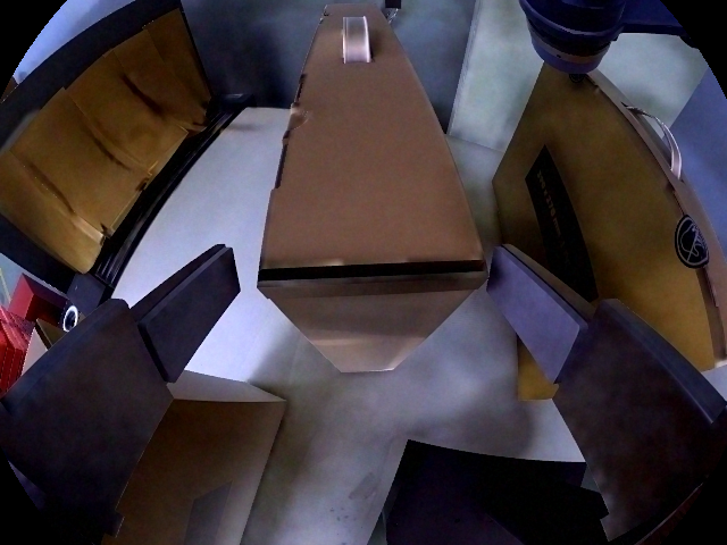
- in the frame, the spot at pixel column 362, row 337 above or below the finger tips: below
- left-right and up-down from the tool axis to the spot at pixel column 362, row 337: left 0.0 in, then down 2.2 in
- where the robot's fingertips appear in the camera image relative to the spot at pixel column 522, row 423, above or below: above
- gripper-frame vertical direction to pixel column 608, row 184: up
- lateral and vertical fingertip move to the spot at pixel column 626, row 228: right 9.2 in, then up 0.1 in
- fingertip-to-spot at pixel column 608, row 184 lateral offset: right 9.3 in
